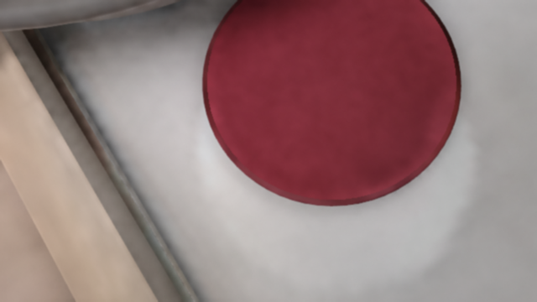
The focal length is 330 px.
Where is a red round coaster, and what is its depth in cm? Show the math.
Position in the image: (299, 105)
Edge pixels: (204, 103), (459, 103)
Size in the image = 459 − 204 = 255 px
Real size ≈ 8.6 cm
Distance from the camera = focal length × real size ÷ size in the image = 330 × 8.6 ÷ 255 = 11.1 cm
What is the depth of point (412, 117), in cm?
11.0
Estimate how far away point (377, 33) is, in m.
0.116
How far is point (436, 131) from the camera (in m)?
0.109
